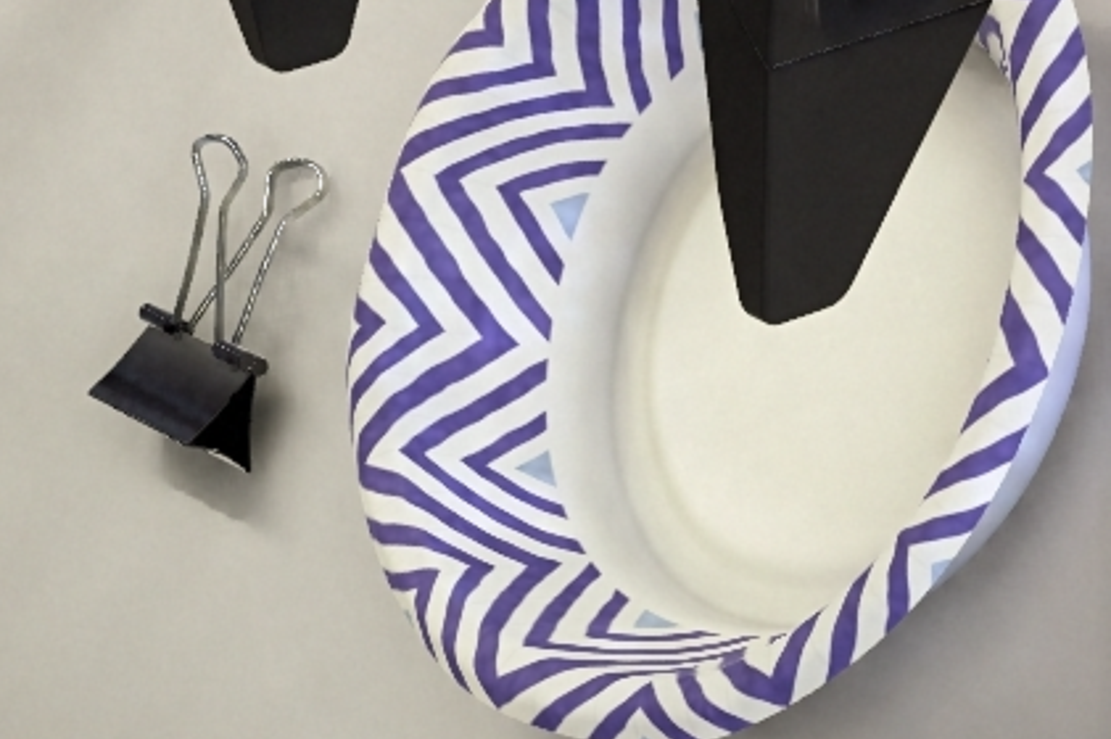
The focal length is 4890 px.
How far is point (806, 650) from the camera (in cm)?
70.7
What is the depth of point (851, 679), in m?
0.750
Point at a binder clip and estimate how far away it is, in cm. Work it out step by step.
Location: (201, 378)
Edge pixels: (166, 437), (281, 161)
Size in the image = sqrt((281 - 166)**2 + (437 - 161)**2) = 299 px
True size ~ 5.6 cm
Depth = focal length * true size / size in the image = 4890 * 5.6 / 299 = 91.6 cm
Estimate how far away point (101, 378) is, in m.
0.880
